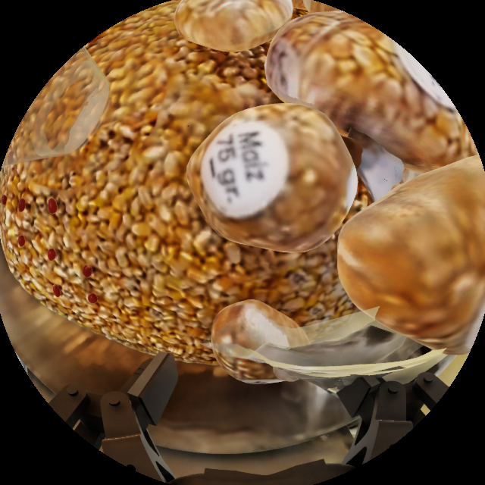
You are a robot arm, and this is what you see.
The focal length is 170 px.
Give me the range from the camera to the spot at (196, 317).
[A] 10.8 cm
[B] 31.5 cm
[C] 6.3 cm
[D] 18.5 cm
[A]

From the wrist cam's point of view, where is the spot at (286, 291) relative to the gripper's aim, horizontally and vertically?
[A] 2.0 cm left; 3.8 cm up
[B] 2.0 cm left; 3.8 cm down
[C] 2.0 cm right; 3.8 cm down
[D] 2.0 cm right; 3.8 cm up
[D]

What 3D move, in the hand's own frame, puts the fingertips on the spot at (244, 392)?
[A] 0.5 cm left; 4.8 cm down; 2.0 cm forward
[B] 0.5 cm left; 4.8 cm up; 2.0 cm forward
[A]

